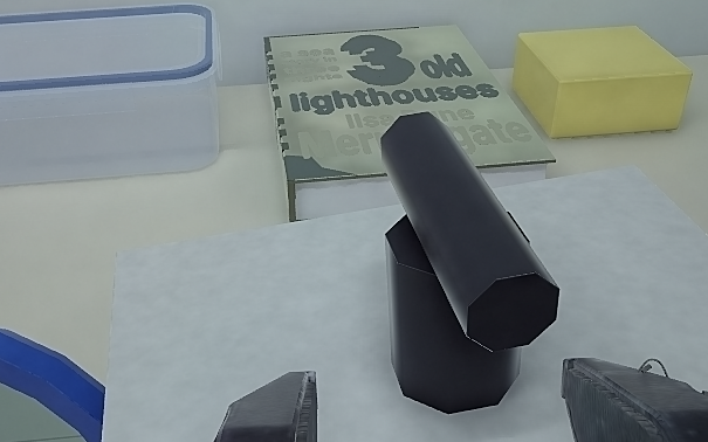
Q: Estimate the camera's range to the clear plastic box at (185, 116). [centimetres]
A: 52.9 centimetres
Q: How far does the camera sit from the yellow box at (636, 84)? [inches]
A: 22.7 inches
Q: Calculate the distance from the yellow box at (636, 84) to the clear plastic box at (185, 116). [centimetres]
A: 31.4 centimetres
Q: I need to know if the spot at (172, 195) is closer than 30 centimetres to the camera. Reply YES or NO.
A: NO
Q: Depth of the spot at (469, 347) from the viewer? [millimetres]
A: 131 millimetres
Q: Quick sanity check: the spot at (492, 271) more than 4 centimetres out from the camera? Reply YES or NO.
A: YES
